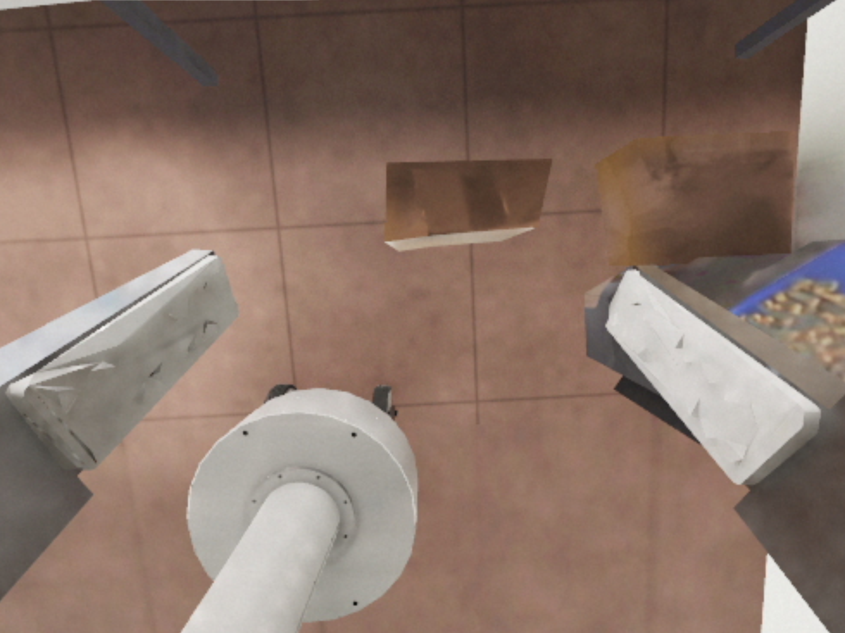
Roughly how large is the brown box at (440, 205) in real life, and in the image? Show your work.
True span ≈ 32.6 cm
Opposite edges: (386, 207), (542, 202)
Apparent span = √((542 - 386)² + (207 - 202)²) = 156 px
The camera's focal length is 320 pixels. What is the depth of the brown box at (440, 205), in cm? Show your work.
Distance = focal length · true span / apparent span = 320 · 32.6 / 156 = 66.9 cm
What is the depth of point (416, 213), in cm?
66.9
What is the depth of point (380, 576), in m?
0.779
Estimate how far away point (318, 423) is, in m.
0.732
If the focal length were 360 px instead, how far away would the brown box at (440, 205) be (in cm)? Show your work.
Distance = focal length · true span / apparent span = 360 · 32.6 / 156 = 75.2 cm
